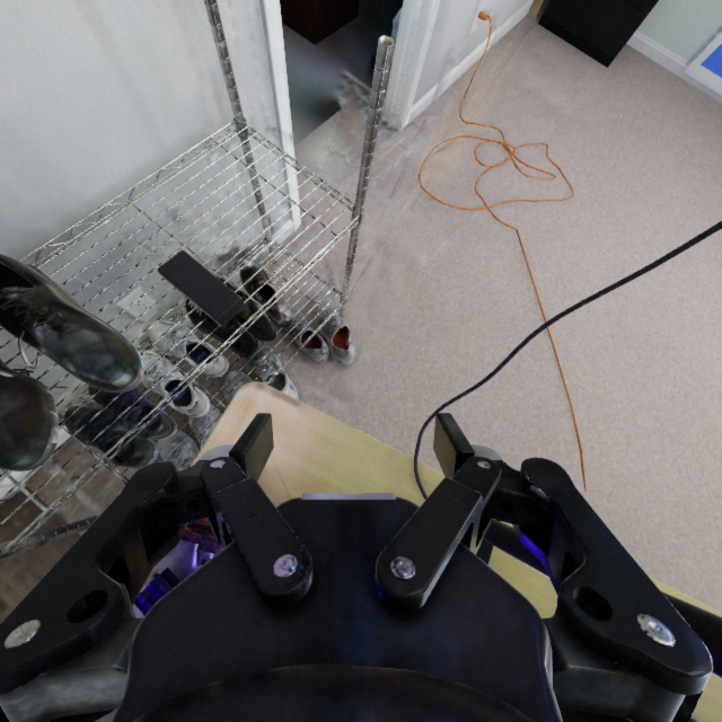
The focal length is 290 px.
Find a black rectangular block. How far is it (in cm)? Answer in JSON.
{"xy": [184, 275], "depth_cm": 54.5}
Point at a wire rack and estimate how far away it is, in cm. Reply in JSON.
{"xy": [210, 5], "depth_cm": 51.3}
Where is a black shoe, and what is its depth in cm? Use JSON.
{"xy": [106, 362], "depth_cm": 45.5}
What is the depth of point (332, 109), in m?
1.56
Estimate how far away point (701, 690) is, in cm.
5.1
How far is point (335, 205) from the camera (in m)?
1.39
